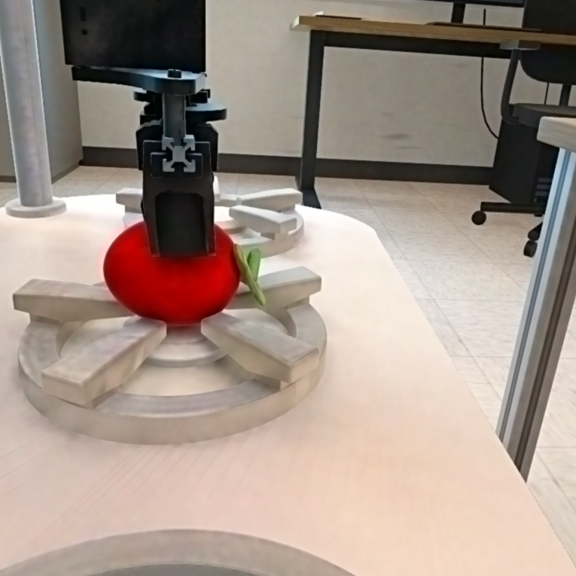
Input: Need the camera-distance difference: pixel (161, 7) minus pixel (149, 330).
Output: -3 cm
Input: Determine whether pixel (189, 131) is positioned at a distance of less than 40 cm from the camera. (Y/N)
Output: Y
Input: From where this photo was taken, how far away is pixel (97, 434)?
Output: 19 cm
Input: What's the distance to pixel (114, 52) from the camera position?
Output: 18 cm
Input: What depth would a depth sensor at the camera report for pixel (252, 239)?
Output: 36 cm
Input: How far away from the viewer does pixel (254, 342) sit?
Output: 21 cm
